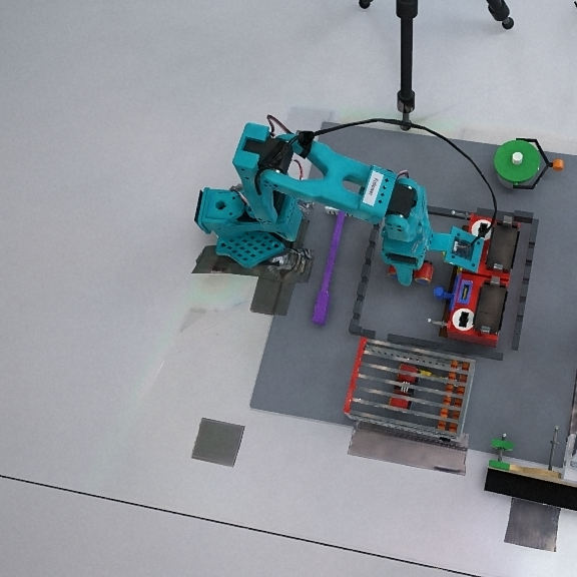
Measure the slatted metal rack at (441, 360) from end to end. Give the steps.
Actual size ≈ 13.7 cm
Opposite edges: (351, 379), (468, 402)
Size in the image = √((468 − 351)² + (402 − 379)²) = 119 px
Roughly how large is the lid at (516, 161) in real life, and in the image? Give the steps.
Actual size ≈ 5.7 cm
Opposite edges: (494, 161), (539, 161)
Size in the image = 539 − 494 = 45 px
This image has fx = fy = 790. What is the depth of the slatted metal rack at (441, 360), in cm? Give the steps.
Distance from the camera = focal length × actual size / size in the image = 790 × 13.7 / 119 = 90.9 cm
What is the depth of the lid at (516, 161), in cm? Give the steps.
Distance from the camera = focal length × actual size / size in the image = 790 × 5.7 / 45 = 100.1 cm
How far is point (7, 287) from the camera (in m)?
1.071
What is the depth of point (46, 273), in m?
1.071
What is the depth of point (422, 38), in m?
1.119
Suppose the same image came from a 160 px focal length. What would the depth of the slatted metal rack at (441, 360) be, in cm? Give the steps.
Distance from the camera = focal length × actual size / size in the image = 160 × 13.7 / 119 = 18.4 cm
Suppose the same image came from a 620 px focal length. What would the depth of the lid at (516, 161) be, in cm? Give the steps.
Distance from the camera = focal length × actual size / size in the image = 620 × 5.7 / 45 = 78.5 cm
